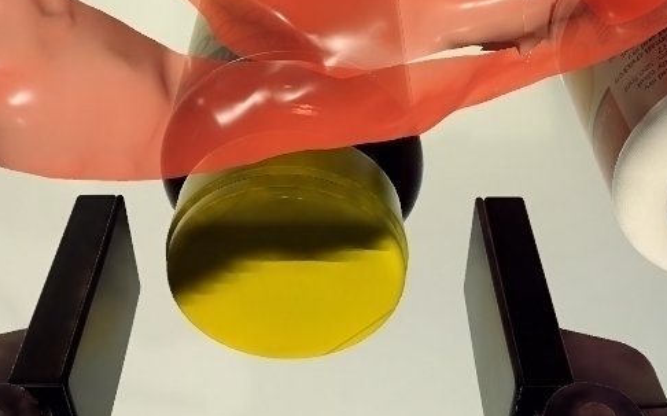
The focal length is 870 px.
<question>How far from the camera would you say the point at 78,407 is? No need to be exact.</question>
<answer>Approx. 11cm.</answer>
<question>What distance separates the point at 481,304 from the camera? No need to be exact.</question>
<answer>Approx. 13cm.</answer>
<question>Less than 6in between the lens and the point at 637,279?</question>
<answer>No.</answer>
